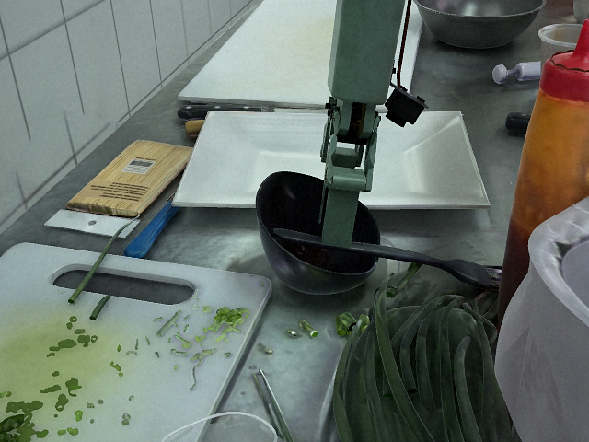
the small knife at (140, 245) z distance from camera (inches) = 25.2
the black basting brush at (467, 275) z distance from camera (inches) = 22.6
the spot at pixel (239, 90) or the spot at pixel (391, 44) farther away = spot at pixel (239, 90)
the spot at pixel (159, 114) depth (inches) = 36.0
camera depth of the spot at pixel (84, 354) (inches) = 20.6
